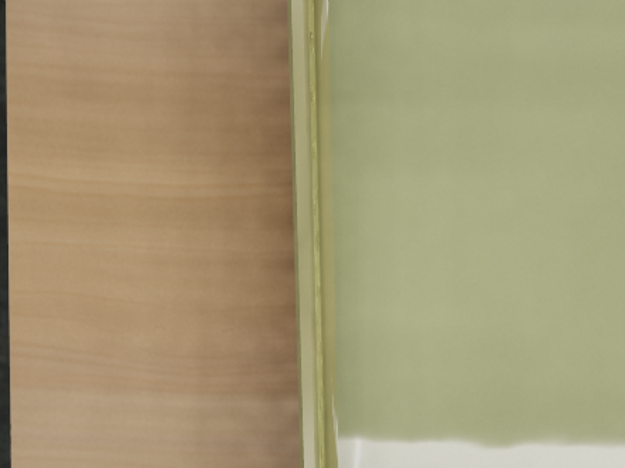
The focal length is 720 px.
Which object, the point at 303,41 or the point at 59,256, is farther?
the point at 59,256

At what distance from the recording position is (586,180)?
0.847 ft

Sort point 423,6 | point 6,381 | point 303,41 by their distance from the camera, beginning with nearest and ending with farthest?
1. point 303,41
2. point 423,6
3. point 6,381

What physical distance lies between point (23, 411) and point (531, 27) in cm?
22.9

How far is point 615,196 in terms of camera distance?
259mm

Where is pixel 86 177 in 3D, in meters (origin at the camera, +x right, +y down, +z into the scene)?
(-0.080, -0.020, 0.256)

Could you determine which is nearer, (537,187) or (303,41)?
(303,41)

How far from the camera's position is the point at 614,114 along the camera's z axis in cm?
25.6

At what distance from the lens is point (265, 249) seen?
26.1 centimetres

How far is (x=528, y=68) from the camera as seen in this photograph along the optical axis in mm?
253

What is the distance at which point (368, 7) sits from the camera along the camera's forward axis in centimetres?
24.9

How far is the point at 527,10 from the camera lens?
25.1 centimetres

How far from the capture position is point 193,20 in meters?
0.251

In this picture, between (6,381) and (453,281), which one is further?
(6,381)

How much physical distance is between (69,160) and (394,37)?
0.401 feet

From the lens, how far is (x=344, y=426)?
26.6 cm

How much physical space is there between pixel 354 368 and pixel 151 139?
0.110 metres

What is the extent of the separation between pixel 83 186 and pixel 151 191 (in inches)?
0.94

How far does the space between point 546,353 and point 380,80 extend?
0.117 meters

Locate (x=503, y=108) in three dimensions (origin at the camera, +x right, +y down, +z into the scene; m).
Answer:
(0.067, -0.044, 0.254)

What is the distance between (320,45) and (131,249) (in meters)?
0.098

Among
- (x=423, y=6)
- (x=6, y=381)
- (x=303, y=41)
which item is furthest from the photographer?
(x=6, y=381)

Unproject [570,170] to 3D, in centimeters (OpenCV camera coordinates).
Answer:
(9.2, -2.3, 25.7)
